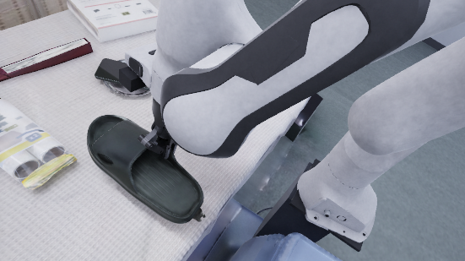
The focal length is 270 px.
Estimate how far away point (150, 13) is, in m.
0.84
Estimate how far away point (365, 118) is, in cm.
38.3
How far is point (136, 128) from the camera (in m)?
0.52
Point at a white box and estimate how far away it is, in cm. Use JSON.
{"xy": [120, 19], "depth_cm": 78.1}
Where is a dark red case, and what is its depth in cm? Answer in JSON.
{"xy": [62, 54], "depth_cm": 68.1}
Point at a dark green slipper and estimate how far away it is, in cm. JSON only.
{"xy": [123, 165], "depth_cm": 47.8}
